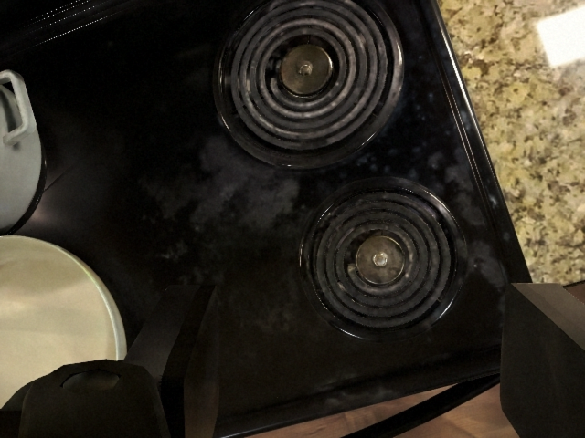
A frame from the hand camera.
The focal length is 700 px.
point x=434, y=411 camera depth = 0.798 metres.
viewer distance to point x=75, y=135 = 0.881 metres.
viewer distance to point x=365, y=368 = 0.762 metres.
farther from viewpoint point x=531, y=407 vs point x=515, y=191 = Point x=515, y=191.
